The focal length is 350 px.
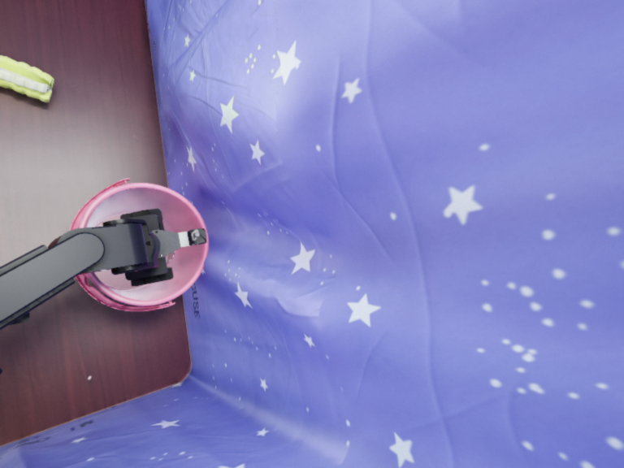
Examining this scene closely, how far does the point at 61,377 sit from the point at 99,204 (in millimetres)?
340

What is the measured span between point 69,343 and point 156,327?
0.505ft

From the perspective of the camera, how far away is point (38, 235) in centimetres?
63.7

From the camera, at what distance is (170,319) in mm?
765

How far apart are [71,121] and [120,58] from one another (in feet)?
0.627

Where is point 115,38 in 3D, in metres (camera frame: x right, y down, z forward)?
(-0.437, -0.435, 0.770)

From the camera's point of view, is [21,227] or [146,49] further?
[146,49]

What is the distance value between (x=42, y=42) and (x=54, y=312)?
526 mm

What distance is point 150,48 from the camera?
0.818 metres

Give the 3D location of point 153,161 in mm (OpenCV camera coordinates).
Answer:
(-361, -165, 787)

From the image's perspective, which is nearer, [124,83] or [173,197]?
[173,197]

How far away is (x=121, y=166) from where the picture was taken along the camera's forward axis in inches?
29.25

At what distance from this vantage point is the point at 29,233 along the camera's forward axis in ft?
2.065

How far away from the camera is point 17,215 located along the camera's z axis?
622 millimetres

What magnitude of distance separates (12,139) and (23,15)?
250mm

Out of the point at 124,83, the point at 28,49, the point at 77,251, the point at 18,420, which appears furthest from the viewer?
the point at 124,83

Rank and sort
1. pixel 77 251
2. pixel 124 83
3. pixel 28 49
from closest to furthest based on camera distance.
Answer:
pixel 77 251 → pixel 28 49 → pixel 124 83

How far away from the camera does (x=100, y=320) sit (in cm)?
68.1

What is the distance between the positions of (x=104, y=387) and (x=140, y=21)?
809 millimetres

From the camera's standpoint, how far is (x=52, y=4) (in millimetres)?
701

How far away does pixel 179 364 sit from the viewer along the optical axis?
76.5cm

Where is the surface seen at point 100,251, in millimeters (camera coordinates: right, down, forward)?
(-269, 22, 440)

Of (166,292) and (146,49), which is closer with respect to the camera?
(166,292)
